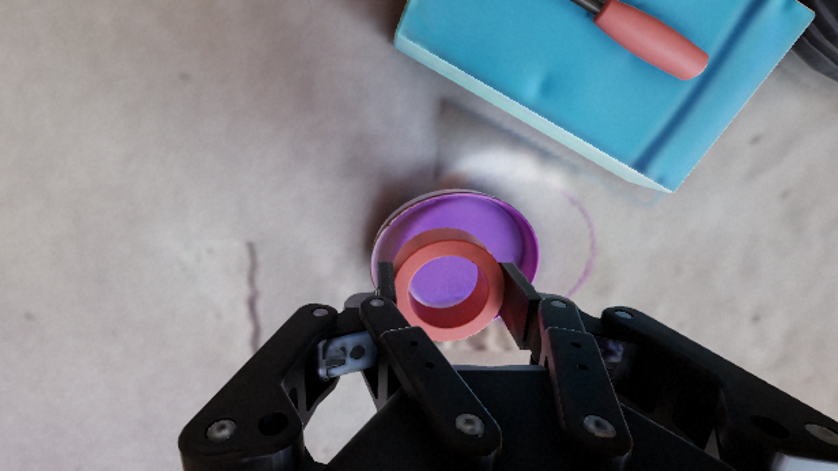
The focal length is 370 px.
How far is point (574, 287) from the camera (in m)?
0.238
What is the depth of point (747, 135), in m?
0.209
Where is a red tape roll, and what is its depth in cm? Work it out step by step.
Pixel: (463, 244)
Opposite edges: (412, 237), (481, 330)
Size in pixels = √((481 − 412)² + (330 − 237)²) = 116 px
True size ≈ 5.1 cm
Depth = focal length × true size / size in pixels = 370 × 5.1 / 116 = 16.3 cm
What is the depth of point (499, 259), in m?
0.229
